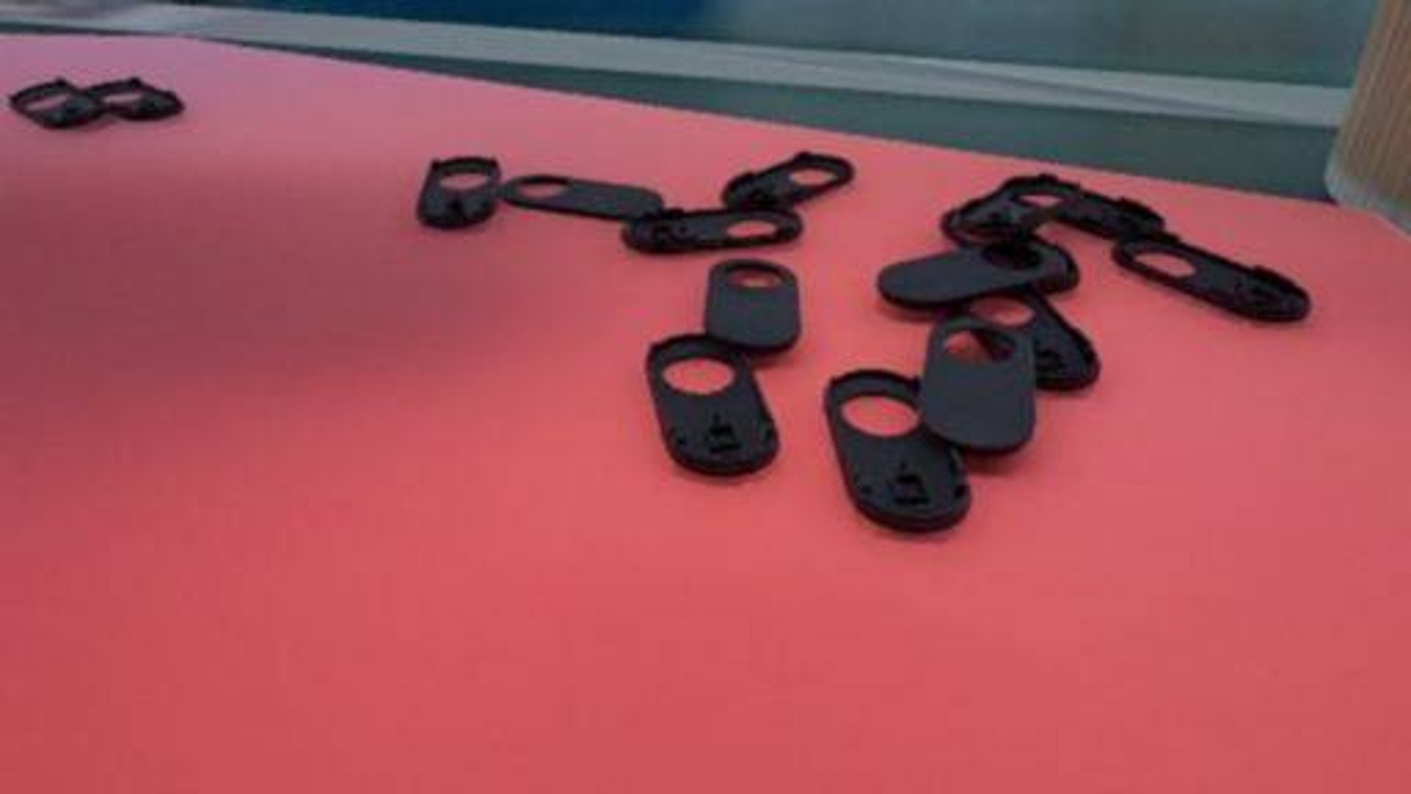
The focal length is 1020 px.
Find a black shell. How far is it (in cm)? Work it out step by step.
Pixel: (742, 323)
Opposite edges: (705, 307), (798, 307)
Apparent span = 798 - 705 = 93 px
Actual span ≈ 1.4 cm
Distance = focal length * actual span / apparent span = 1020 * 1.4 / 93 = 15.4 cm
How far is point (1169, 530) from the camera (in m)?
0.114
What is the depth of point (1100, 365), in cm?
14.0
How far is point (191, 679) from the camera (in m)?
0.095
